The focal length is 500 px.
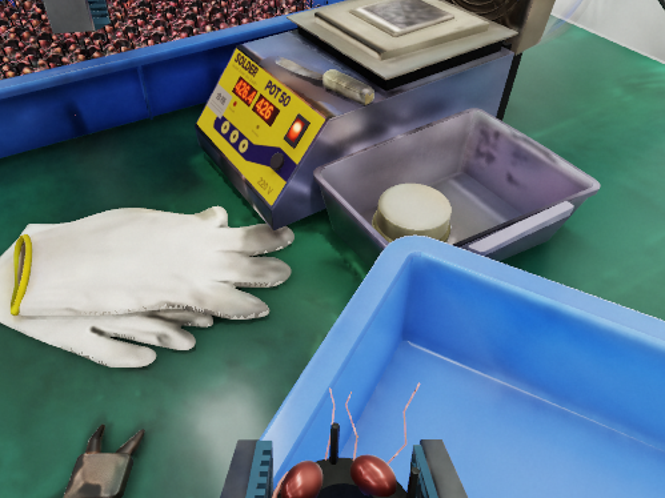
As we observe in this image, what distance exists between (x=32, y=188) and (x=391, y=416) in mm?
360

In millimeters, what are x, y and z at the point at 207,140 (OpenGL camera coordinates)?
(-109, 94, -432)

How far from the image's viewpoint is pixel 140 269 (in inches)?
13.32

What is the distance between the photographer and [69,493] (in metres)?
0.24

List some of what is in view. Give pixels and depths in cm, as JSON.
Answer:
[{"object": "tool handle", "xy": [361, 95], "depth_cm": 35.0}, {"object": "green handled pliers", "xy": [88, 474], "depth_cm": 25.0}, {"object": "copper coil", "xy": [364, 497], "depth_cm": 11.6}, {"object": "white gloves", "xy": [52, 286], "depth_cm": 32.7}]

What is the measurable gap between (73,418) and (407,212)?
0.813 ft

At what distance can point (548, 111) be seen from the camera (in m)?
0.53

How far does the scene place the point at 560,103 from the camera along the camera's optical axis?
54.2 cm

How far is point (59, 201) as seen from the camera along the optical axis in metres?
0.41

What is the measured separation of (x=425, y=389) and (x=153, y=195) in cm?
27.7

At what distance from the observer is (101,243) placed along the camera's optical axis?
0.36m

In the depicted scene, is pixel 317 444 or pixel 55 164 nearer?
pixel 317 444

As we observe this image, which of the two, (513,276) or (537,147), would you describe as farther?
(537,147)

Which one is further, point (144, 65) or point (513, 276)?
point (144, 65)

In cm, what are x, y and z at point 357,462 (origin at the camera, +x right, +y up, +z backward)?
(0.6, -5.1, -11.7)

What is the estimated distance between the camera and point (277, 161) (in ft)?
1.20

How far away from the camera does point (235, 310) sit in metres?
0.33
